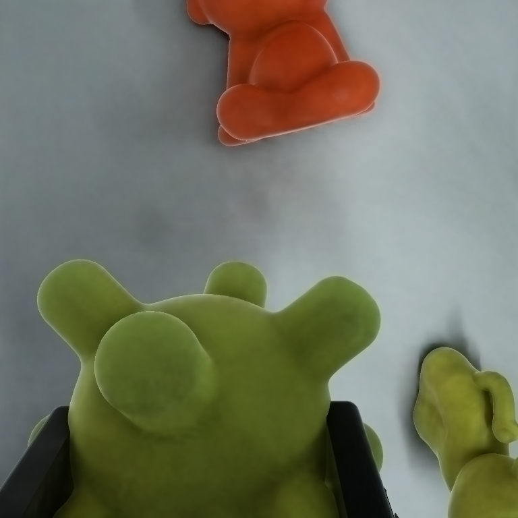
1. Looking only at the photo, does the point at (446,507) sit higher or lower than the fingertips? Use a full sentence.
In the photo, the point at (446,507) appears lower than the fingertips.
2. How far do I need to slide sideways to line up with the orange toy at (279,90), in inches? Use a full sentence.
Measured left/right from the fingertips, the orange toy at (279,90) sits 0.7 inches to the right.
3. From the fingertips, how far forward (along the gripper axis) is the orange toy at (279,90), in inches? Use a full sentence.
Ignoring sideways offset, the orange toy at (279,90) is ahead of the fingertips along the tool axis by 4.2 inches.
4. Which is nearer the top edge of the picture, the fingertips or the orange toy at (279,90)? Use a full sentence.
The orange toy at (279,90) is closer to the top edge than the fingertips.
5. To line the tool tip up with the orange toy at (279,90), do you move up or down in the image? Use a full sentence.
To point right at the orange toy at (279,90), the image-frame shift for the gripper is up.
